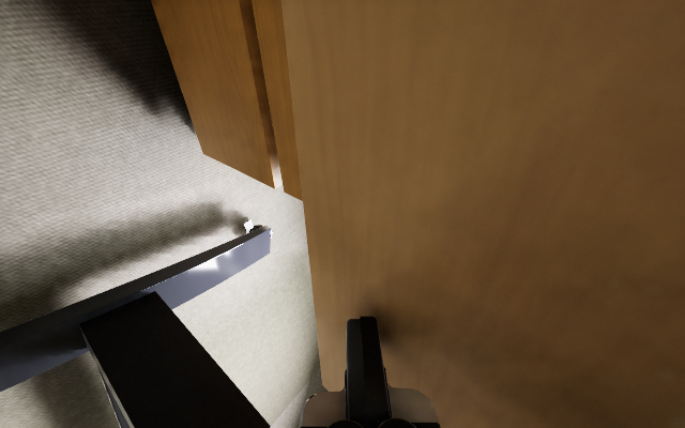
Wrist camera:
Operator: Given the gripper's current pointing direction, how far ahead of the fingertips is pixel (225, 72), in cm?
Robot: About 32.0 cm along the axis.
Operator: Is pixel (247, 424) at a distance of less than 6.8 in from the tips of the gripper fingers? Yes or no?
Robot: No
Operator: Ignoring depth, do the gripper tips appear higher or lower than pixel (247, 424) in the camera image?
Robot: The gripper tips are higher in the camera image.
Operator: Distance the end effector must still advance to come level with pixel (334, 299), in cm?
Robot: 1.7 cm in the pointing direction.
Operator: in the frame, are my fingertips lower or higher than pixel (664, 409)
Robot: In the frame, the fingertips appear higher than pixel (664, 409).
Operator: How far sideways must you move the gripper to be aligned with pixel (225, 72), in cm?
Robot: Around 15.0 cm left.
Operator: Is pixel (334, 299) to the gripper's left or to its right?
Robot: Left, as far as I can tell.
